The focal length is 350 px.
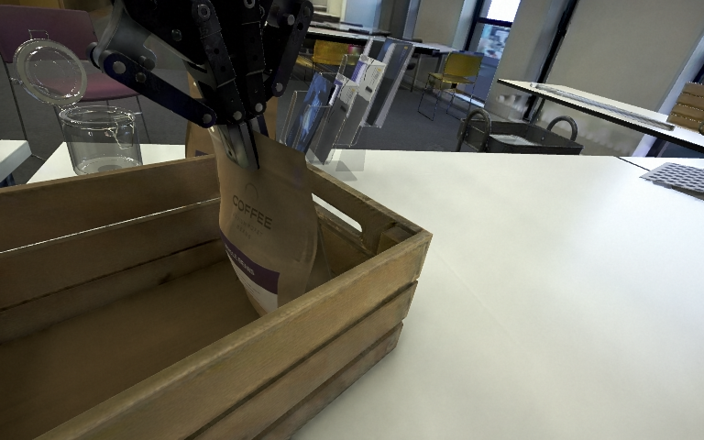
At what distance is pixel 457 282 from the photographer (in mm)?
464

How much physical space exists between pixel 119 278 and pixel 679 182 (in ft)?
4.24

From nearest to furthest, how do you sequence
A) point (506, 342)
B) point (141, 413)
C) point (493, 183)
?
point (141, 413)
point (506, 342)
point (493, 183)

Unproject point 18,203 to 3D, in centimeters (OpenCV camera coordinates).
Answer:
(-23.9, -1.2, 25.4)

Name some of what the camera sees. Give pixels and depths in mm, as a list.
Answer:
- clear glass jar (61,76): 558 mm
- clear leaflet holder (315,149): 618 mm

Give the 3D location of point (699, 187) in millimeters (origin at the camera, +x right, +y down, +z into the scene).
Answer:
(923, -86, 937)

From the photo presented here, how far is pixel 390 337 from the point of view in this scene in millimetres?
331

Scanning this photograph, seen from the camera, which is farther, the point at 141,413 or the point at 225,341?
the point at 225,341

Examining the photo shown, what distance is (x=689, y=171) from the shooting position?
106.9 cm

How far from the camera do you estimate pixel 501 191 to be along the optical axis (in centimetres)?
76.2

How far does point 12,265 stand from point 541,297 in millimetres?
548

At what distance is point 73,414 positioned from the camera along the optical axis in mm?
253

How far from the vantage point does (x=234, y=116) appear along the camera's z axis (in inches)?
8.26

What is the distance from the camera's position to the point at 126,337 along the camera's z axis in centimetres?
31.3

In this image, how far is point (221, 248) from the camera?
409 millimetres

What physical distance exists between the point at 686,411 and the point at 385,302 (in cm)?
32.8

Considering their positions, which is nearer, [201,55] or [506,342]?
[201,55]

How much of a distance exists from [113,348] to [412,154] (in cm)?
73.0
